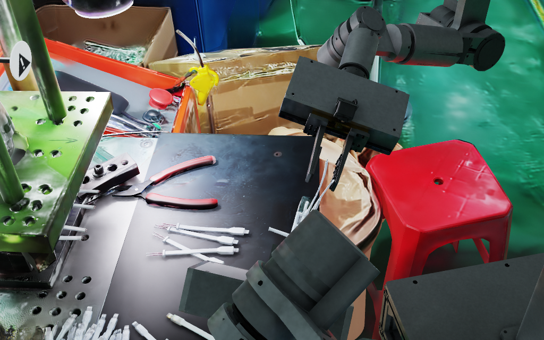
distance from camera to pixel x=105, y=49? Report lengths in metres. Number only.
2.000

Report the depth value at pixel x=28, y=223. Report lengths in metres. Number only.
0.698

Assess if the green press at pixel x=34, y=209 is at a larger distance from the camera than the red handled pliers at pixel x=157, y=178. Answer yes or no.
no

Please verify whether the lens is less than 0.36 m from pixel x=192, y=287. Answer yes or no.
no

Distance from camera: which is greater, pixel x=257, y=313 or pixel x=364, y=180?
pixel x=364, y=180

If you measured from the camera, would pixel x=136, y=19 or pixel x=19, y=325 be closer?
pixel x=19, y=325

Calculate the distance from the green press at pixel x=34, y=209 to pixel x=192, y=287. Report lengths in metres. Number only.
0.221

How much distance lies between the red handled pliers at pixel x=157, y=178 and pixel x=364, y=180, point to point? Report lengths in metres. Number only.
0.656

